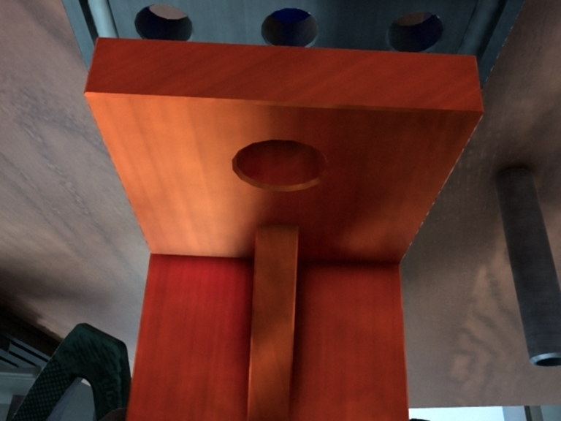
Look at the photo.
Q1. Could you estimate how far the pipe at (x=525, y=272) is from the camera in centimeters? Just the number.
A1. 28.2

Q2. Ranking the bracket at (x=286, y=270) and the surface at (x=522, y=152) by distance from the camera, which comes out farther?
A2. surface at (x=522, y=152)

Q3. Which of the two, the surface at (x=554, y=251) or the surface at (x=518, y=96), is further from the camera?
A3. surface at (x=554, y=251)

